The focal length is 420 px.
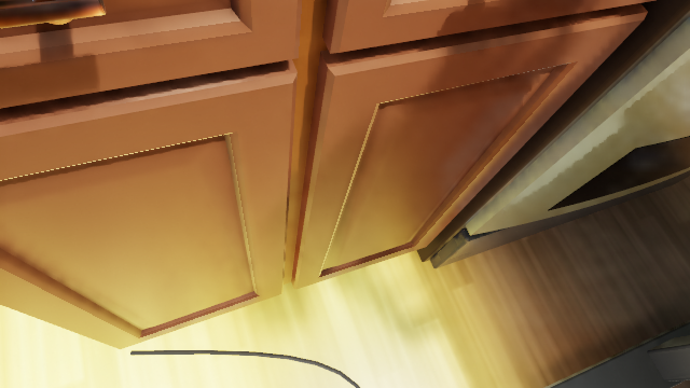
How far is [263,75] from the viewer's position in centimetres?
25.7

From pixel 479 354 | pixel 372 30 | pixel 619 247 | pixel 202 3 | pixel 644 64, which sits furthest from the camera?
pixel 619 247

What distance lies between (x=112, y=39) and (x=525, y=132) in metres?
0.420

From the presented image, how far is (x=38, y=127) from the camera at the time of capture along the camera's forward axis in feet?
0.732

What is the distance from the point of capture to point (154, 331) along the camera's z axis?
668 mm

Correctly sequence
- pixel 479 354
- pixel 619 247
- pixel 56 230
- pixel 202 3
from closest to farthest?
pixel 202 3, pixel 56 230, pixel 479 354, pixel 619 247

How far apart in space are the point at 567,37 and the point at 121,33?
31.1 centimetres

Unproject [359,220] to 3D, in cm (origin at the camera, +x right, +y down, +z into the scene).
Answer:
(1.9, 3.5, 55.1)

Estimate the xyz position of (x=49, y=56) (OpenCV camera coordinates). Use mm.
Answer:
(-134, -62, 191)

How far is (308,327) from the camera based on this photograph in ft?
2.840

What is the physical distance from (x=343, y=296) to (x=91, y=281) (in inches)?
22.05

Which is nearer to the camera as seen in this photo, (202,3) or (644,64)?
(202,3)

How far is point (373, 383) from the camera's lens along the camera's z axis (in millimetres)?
837

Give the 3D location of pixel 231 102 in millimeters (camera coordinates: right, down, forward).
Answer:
(-70, -56, 259)

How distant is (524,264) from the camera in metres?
1.001

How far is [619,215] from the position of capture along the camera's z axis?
3.629 feet

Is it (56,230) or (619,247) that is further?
(619,247)

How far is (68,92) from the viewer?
0.210 m

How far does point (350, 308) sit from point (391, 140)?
590 mm

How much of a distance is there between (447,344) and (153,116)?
0.811 meters

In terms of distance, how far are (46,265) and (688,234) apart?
1.383m

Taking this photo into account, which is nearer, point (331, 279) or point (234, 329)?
point (234, 329)

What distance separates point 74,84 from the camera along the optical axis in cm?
20.7
